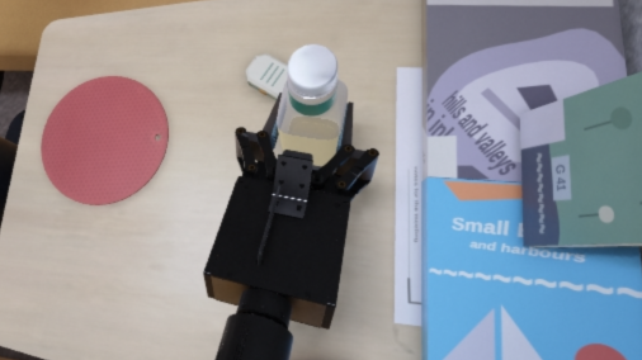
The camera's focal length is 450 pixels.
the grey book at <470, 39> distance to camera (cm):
55.4
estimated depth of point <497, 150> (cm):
52.8
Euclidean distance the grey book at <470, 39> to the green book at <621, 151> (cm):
19.4
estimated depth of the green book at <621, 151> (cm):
43.6
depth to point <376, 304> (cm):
51.4
